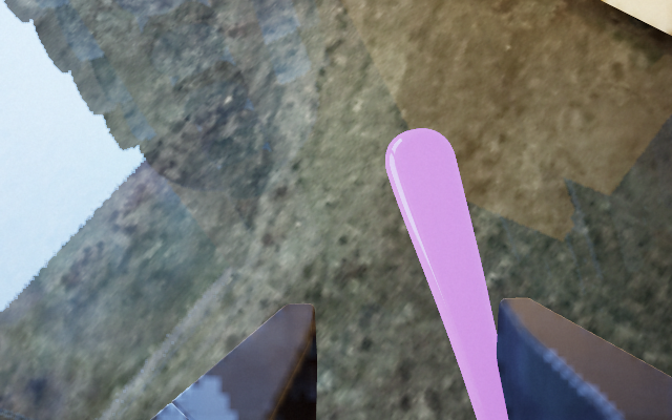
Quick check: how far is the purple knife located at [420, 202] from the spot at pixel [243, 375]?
It's about 16.2 cm.

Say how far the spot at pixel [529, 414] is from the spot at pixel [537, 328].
1.0 cm or so.

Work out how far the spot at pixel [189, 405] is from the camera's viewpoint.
7.6 cm, roughly.

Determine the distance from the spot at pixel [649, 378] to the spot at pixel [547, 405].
Estimated: 1.3 cm.

